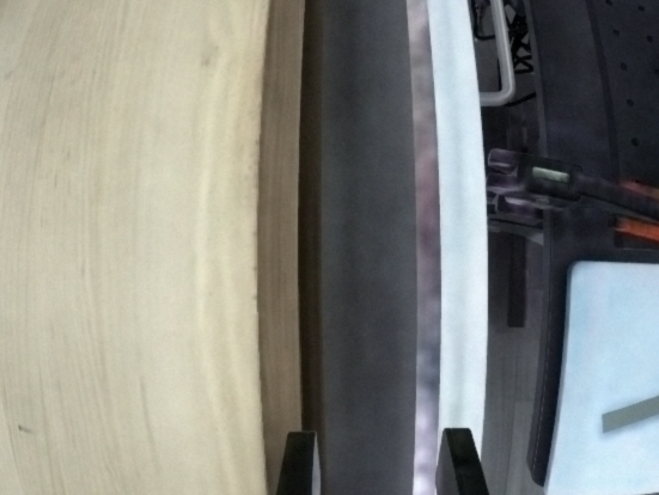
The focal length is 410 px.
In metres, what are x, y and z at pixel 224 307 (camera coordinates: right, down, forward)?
(-0.031, 0.017, 0.118)

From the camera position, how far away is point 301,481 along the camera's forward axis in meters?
0.08

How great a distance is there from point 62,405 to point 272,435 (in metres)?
0.10

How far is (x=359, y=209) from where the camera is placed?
270 mm

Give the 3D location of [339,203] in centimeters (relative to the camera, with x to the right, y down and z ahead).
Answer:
(0.6, -2.9, 27.4)

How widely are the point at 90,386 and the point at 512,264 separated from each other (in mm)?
805

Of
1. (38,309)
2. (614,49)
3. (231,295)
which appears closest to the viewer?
(231,295)

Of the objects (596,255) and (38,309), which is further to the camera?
(596,255)

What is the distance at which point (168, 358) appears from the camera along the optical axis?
0.404ft

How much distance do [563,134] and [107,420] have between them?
273mm

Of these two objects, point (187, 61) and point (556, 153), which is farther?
point (556, 153)

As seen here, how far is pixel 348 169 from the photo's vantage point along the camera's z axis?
0.897 ft

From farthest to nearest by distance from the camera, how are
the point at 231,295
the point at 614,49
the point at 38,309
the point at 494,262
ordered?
1. the point at 494,262
2. the point at 614,49
3. the point at 38,309
4. the point at 231,295

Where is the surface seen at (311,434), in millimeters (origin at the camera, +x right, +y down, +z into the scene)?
(-5, 45, 94)

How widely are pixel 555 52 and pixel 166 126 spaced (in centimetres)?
23.2

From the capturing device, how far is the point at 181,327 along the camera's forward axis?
0.12 meters

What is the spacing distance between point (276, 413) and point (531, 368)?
0.90 m

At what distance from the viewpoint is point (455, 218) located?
151 millimetres

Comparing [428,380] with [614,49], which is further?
[614,49]

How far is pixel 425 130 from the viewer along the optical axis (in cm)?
18.1

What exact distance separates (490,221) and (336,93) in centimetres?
14.5

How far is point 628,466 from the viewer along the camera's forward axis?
7.13 inches

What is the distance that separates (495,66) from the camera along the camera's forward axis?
0.91 m
